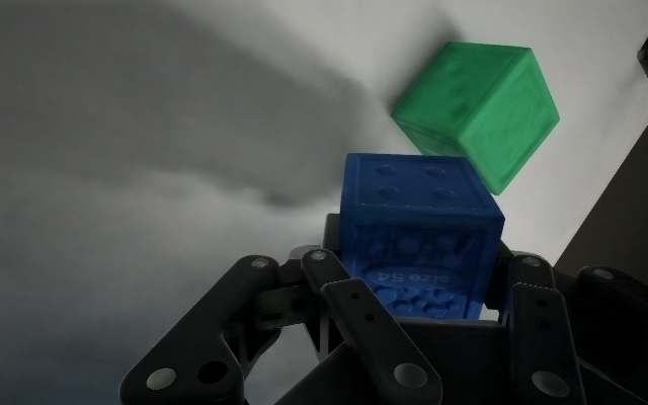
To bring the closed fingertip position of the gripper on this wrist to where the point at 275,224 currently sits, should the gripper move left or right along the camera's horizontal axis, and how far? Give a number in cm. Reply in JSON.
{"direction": "left", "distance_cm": 6.1}

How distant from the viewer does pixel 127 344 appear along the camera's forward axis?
0.195 meters

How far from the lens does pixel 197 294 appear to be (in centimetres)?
20.2

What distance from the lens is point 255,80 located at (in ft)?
0.563

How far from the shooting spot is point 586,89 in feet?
0.966

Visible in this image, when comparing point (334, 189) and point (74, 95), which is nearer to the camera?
point (74, 95)

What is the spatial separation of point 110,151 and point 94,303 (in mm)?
74

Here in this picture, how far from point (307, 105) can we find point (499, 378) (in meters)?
0.146

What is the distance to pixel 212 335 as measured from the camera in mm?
87

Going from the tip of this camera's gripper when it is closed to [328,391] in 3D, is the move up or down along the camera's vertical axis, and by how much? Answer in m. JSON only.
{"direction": "down", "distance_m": 0.024}

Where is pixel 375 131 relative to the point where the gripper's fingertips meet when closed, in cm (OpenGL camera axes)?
(-0.5, 5.3, -4.4)

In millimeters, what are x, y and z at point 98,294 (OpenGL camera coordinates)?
(-105, -43, -177)

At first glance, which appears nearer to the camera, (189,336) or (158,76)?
(189,336)

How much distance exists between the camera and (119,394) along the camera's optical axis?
0.073 m

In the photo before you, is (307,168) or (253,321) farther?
(307,168)

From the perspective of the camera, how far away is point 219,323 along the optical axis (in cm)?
9.1

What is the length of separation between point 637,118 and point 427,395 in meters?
0.408

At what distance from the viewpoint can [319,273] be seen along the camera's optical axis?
0.111 metres

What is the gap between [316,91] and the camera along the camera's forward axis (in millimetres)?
188

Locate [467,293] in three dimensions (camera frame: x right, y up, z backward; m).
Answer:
(0.052, -0.033, -0.138)

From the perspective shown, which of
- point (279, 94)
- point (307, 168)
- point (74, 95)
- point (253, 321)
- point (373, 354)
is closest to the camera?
point (373, 354)

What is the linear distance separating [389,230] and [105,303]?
0.142 m

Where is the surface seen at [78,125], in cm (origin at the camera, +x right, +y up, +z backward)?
(-9.5, 3.0, -14.7)

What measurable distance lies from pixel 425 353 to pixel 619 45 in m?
0.329

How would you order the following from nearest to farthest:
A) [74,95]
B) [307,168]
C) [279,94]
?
1. [74,95]
2. [279,94]
3. [307,168]

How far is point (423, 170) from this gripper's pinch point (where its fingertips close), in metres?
0.030
